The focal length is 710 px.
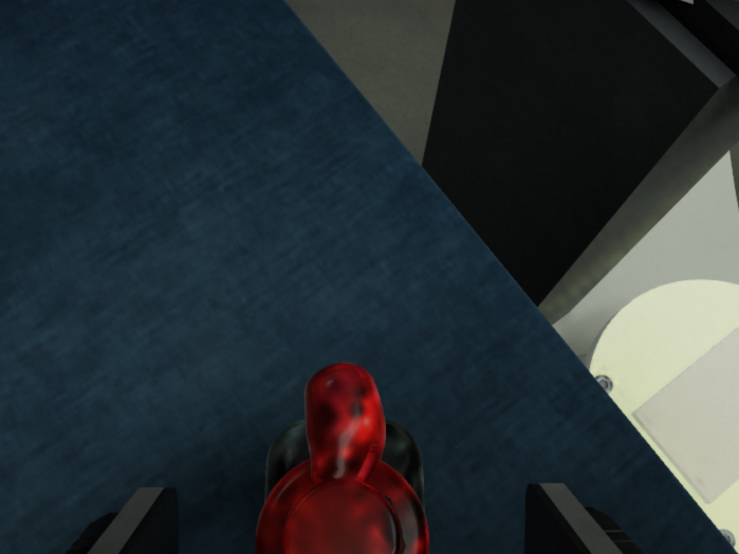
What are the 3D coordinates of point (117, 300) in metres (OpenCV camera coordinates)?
(-0.081, 0.008, 0.227)

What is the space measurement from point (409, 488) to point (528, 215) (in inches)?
14.04

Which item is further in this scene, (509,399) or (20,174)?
(20,174)

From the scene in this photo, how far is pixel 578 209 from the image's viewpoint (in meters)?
0.396

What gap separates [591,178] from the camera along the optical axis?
14.49 inches

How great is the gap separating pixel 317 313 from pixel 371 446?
119mm

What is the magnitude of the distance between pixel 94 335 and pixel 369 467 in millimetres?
142

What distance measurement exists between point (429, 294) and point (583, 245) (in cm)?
21.2

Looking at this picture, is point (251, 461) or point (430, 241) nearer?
point (251, 461)

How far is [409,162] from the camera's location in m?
0.248

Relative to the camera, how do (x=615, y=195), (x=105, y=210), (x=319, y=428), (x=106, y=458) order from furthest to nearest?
(x=615, y=195) > (x=105, y=210) > (x=106, y=458) > (x=319, y=428)

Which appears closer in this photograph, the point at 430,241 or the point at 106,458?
the point at 106,458

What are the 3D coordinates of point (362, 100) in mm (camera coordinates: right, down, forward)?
(-3, -64, 257)

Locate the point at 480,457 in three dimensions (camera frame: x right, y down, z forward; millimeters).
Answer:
(33, 54, 214)

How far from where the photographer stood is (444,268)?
23.4 cm

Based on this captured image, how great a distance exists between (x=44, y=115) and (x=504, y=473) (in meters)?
0.198

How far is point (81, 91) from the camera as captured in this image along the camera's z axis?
254 mm

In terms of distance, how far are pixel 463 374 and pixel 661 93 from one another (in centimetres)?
15.7

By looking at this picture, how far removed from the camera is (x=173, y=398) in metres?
0.217

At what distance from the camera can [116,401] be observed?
0.216 m

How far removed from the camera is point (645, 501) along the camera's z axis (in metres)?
0.211

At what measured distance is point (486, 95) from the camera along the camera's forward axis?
0.408m

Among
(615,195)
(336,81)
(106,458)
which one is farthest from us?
(615,195)
